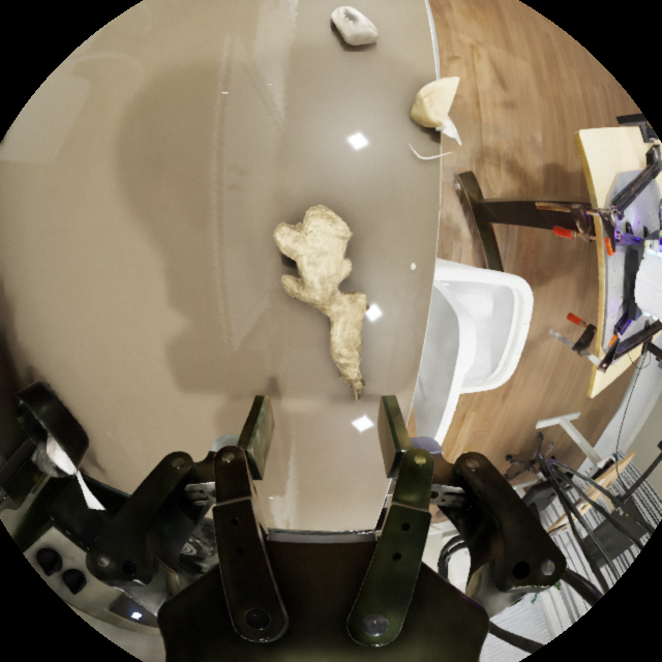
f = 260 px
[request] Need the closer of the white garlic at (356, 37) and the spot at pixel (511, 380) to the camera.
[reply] white garlic at (356, 37)
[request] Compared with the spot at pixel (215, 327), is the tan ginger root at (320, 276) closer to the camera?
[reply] Yep.
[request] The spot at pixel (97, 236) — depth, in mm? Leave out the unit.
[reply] 136
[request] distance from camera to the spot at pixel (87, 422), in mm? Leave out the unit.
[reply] 215
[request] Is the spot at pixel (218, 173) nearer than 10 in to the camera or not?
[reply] Yep.
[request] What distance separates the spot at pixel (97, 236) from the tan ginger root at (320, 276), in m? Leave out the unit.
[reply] 0.181
